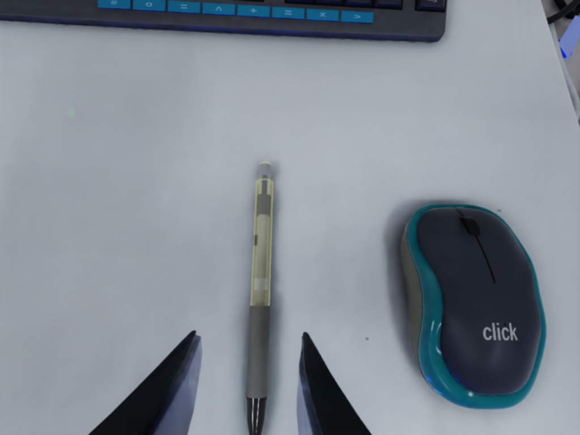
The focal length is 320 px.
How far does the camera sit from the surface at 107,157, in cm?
about 18.6cm

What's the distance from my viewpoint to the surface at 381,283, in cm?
about 17.0cm

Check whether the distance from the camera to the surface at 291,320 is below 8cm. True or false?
false

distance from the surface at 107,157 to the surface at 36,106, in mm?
about 58mm

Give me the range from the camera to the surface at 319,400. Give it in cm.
about 7.2cm

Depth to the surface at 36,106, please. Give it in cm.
about 19.4cm

